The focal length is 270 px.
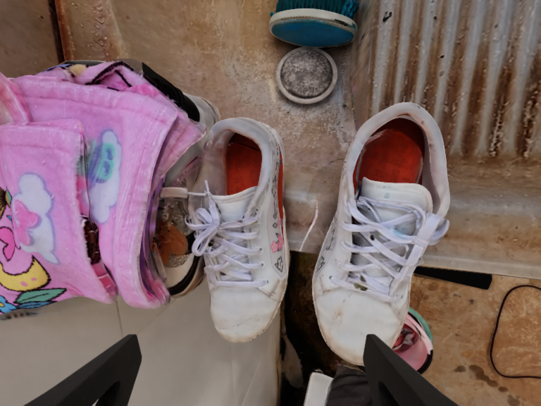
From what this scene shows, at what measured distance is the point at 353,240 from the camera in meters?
0.21

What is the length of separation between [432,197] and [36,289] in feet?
1.09

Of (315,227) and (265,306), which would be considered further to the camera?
(315,227)

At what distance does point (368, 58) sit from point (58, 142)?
1.112 ft

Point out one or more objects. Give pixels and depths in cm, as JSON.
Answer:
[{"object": "white sneaker", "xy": [372, 257], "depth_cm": 19.6}]

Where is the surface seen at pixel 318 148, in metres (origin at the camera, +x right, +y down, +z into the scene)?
(0.069, -0.079, 0.386)

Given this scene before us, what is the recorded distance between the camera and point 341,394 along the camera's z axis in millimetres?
1220

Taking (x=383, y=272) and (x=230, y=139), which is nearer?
(x=383, y=272)

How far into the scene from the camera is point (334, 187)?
28.1 centimetres

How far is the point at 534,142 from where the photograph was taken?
0.24 meters

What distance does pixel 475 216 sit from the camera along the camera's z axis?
0.23 m

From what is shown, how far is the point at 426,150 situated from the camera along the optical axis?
22.3cm

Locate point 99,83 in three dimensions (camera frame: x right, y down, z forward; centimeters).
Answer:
(-13.1, -9.2, 20.4)

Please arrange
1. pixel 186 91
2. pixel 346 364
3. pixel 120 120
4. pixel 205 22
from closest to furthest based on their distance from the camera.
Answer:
1. pixel 120 120
2. pixel 186 91
3. pixel 205 22
4. pixel 346 364

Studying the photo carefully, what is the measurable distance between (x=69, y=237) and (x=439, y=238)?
0.26 m

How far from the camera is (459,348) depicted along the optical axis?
3.705 feet

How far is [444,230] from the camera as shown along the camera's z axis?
17.1cm

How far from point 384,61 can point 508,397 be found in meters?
1.54
